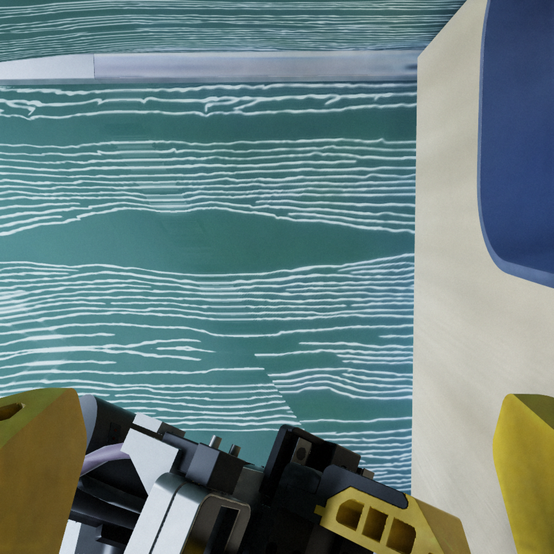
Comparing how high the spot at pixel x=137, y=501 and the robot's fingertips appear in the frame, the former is lower.
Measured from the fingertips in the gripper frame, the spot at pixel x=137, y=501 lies 72 millimeters left, 176 millimeters down and 116 millimeters forward.
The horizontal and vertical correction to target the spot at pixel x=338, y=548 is 26 millimeters right and 188 millimeters down.
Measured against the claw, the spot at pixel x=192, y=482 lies left.
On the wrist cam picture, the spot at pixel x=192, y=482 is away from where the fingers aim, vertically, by 116 millimeters down.
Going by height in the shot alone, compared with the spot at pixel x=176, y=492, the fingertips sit higher.
